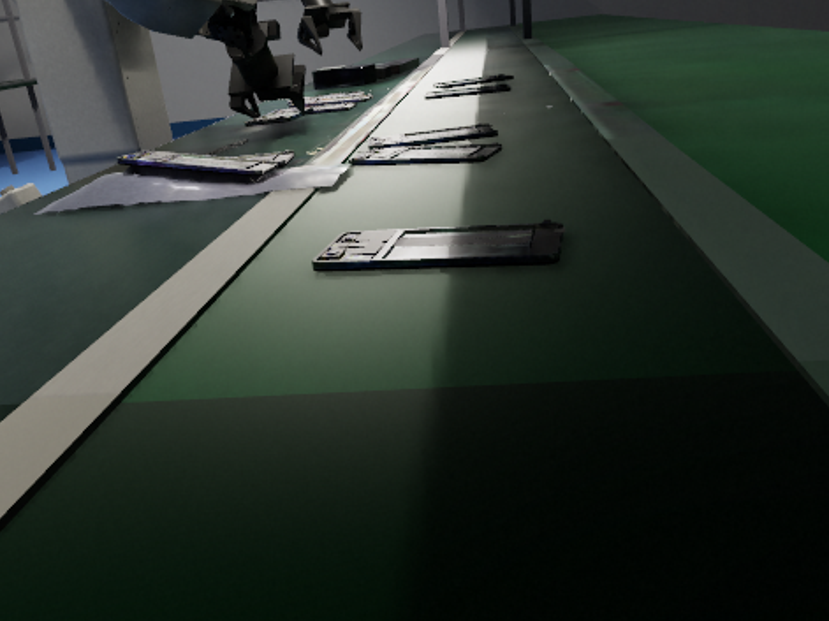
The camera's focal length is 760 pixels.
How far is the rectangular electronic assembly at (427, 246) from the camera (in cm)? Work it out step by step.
Real span ≈ 16.1 cm
Endpoints: (322, 250), (561, 242)
Span in the image = √((561 − 322)² + (250 − 242)²) = 239 px
Depth = focal length × real span / span in the image = 760 × 16.1 / 239 = 51.2 cm
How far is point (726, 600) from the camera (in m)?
0.204
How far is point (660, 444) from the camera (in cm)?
27.7
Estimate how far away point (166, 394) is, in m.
0.361
